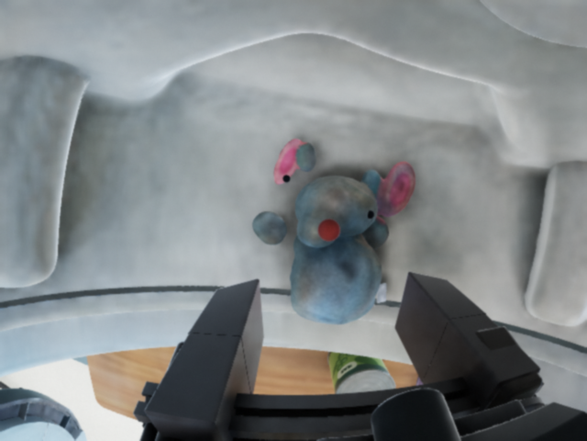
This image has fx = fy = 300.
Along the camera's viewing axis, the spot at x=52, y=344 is 84 mm out.
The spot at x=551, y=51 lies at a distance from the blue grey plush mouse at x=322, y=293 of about 97 mm.
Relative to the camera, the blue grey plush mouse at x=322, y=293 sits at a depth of 104 mm.
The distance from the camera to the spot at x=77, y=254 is 80 mm.
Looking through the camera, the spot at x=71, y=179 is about 73 mm away.
